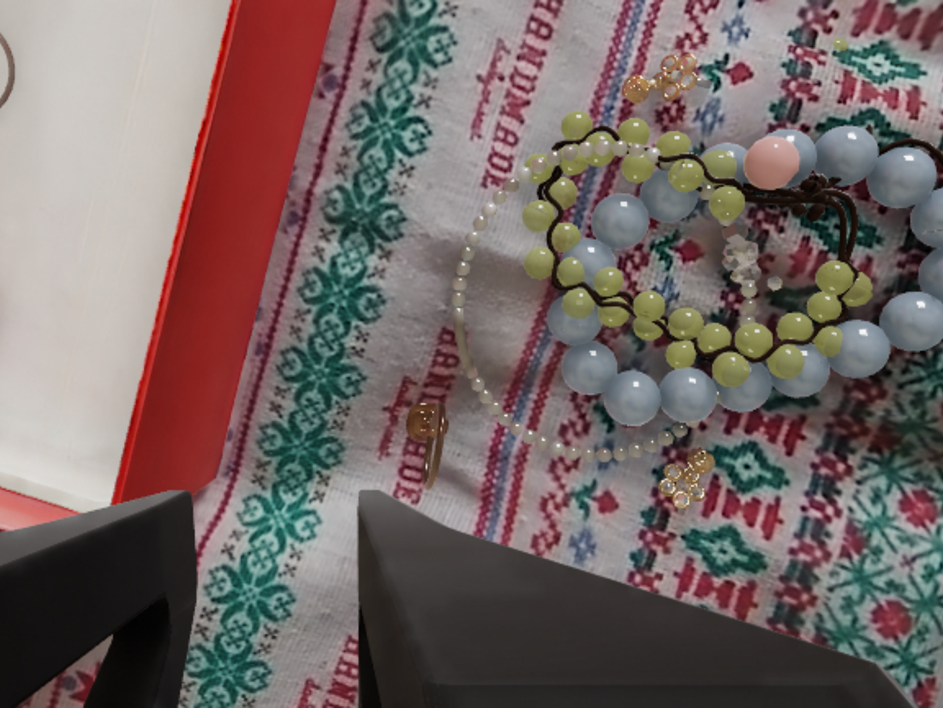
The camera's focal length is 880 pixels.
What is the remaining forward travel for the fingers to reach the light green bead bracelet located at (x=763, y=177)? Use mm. 70 mm forward.
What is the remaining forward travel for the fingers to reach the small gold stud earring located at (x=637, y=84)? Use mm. 87 mm forward.
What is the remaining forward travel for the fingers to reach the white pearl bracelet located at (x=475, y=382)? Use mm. 79 mm forward.
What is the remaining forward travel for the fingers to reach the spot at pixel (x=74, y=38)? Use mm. 71 mm forward.
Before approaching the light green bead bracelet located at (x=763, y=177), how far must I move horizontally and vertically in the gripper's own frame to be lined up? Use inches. Go 3.3 in to the right and 1.4 in up.
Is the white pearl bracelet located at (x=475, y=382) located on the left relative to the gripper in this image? no
